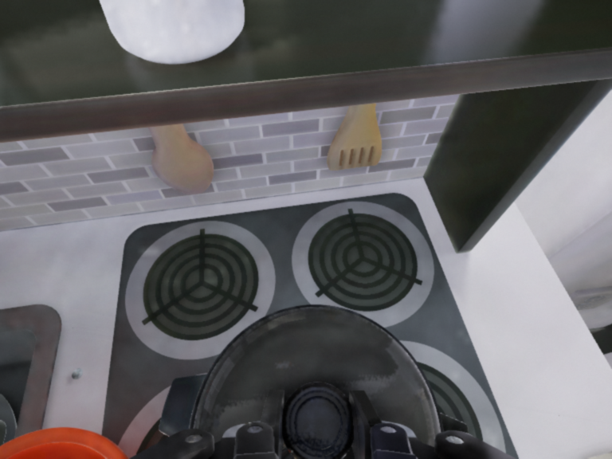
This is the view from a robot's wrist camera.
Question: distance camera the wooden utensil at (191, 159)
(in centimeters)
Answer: 25.8 centimeters

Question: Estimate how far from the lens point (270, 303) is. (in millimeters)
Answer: 272 millimeters

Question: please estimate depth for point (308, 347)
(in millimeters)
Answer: 176 millimeters

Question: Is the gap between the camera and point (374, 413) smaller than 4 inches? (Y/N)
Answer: N

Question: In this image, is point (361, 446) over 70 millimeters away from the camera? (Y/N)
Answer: Y

